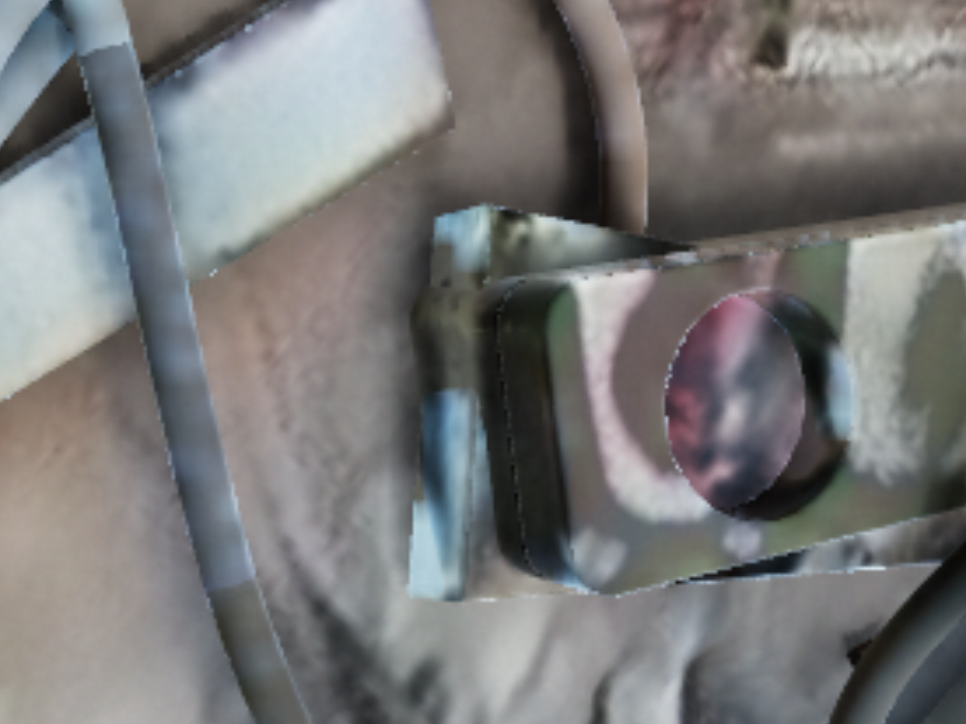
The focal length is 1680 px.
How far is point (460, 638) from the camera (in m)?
0.299
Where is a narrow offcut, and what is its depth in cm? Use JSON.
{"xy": [33, 278], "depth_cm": 25.3}
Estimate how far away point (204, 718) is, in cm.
27.8
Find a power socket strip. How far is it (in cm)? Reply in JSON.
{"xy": [565, 456], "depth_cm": 25.7}
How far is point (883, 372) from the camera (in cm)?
28.6
